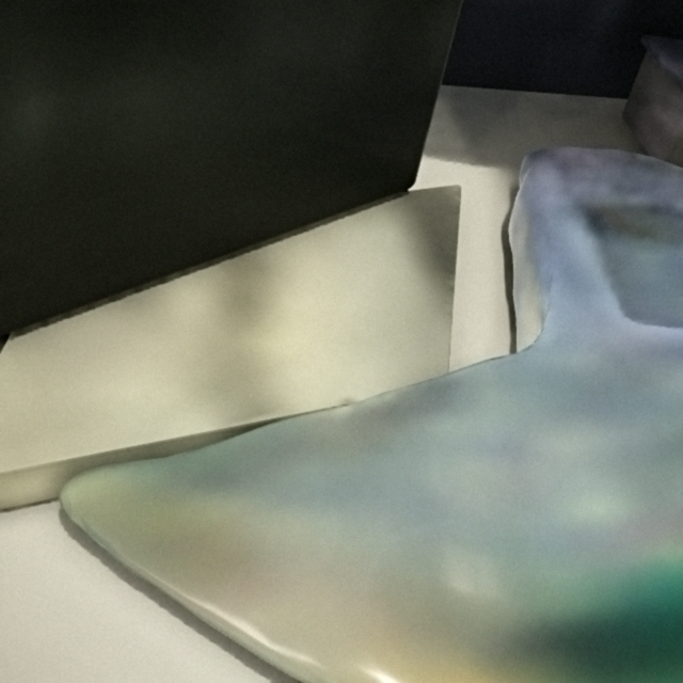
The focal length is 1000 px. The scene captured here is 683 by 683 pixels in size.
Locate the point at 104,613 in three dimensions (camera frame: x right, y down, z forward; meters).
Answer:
(-0.046, 0.053, 0.194)

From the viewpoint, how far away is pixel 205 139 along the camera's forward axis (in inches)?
9.34

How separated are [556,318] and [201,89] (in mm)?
105

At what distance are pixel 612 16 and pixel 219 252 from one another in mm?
249

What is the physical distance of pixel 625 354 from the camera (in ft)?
0.822

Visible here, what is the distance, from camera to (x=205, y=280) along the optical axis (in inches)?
10.32

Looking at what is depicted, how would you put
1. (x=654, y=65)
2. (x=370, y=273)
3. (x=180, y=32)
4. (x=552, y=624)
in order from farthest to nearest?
(x=654, y=65) > (x=370, y=273) > (x=180, y=32) > (x=552, y=624)

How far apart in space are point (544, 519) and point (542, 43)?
11.03 inches

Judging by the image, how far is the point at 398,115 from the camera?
0.943ft

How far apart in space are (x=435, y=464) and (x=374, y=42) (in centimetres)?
11.5

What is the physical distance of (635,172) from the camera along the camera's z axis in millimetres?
335

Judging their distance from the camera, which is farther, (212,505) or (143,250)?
(143,250)

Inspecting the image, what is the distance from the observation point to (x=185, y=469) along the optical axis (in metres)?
0.208

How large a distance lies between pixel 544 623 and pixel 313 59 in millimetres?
144

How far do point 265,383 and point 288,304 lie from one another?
1.27 inches

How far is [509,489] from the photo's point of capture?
213 mm

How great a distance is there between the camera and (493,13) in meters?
0.416

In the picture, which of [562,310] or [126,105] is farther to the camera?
[562,310]

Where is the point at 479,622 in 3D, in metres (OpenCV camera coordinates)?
(0.027, 0.054, 0.193)

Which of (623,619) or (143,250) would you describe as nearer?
(623,619)

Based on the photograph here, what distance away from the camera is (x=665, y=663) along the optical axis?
0.192 meters

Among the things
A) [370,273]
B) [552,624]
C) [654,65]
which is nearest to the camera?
[552,624]

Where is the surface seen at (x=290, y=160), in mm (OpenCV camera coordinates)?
(-13, -48, 264)
